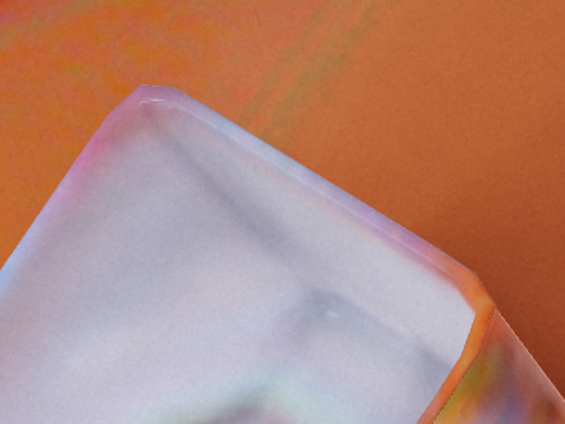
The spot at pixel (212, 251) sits 55.4 centimetres from the camera.
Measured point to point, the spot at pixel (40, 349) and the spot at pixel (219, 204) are 3.4 centimetres apart.
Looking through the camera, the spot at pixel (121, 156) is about 54.0 centimetres away.
